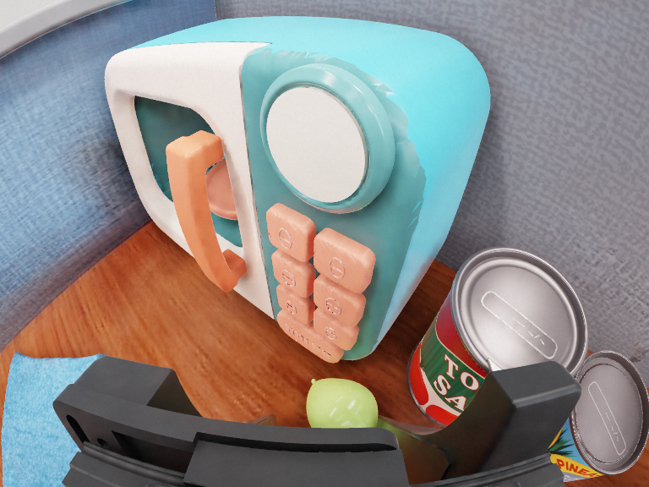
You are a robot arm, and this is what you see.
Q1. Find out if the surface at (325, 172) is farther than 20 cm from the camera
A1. No.

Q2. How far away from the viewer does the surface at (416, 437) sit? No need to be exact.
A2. 8 cm.

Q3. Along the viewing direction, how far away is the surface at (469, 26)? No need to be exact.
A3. 11 cm.

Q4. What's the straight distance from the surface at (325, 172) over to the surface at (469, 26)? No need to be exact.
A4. 12 cm.

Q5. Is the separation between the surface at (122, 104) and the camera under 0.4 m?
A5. Yes.

